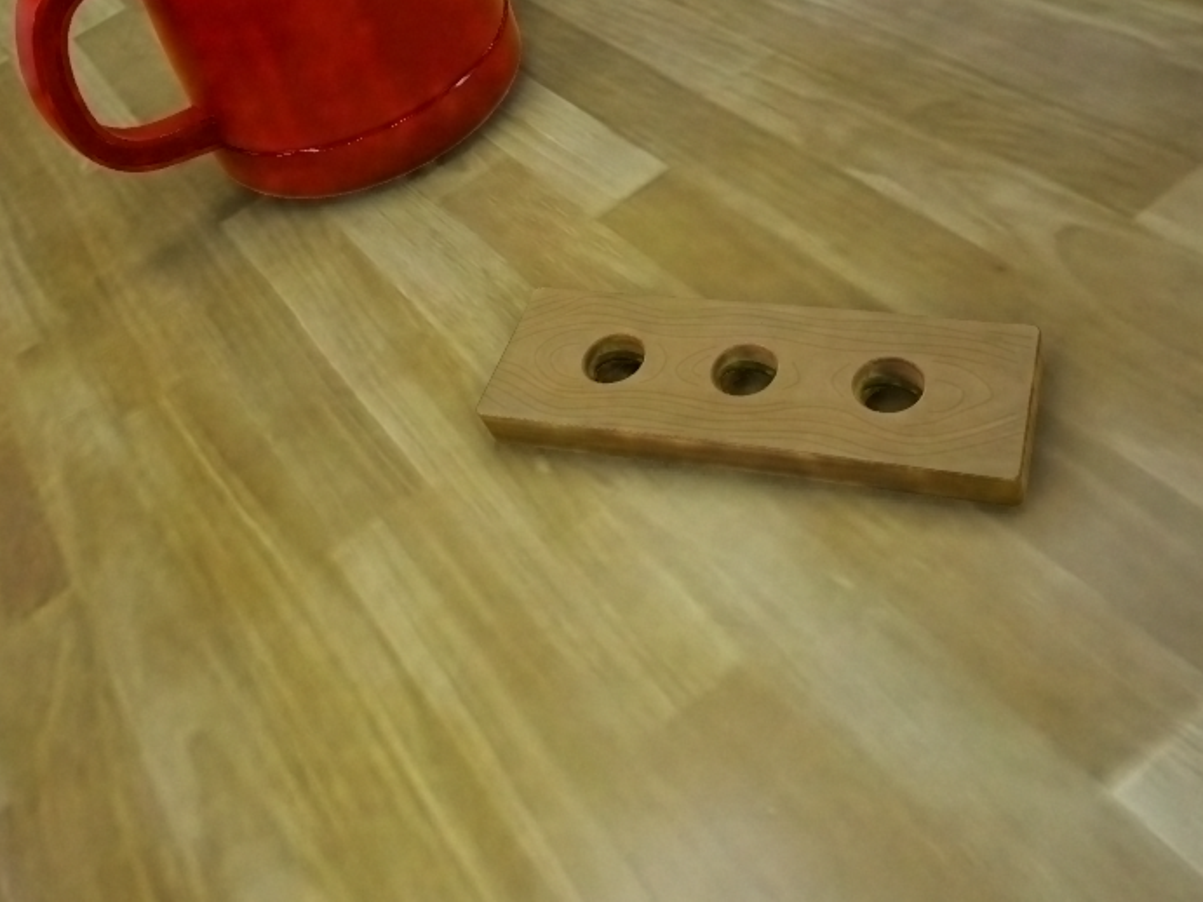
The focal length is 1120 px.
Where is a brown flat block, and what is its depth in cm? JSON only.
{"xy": [530, 399], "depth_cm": 25.2}
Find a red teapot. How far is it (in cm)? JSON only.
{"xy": [357, 67], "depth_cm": 31.5}
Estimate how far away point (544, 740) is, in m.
0.210
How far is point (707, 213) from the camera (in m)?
0.294
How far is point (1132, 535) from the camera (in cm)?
20.5
